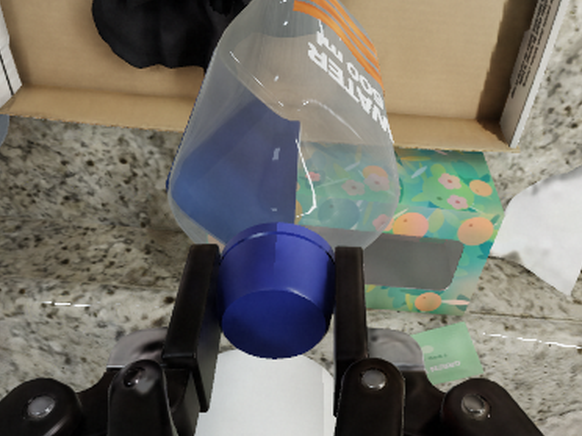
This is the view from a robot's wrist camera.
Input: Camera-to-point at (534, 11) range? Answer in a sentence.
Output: Looking through the camera, the point at (534, 11) is about 414 millimeters away.
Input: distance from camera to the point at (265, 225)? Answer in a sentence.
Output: Relative to the camera, the point at (265, 225) sits at a depth of 144 millimeters.
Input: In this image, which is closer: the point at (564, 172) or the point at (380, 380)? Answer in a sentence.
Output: Of the point at (380, 380) and the point at (564, 172), the one nearer the lens is the point at (380, 380).
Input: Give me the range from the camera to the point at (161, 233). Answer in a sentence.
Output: Looking through the camera, the point at (161, 233) is about 564 millimeters away.
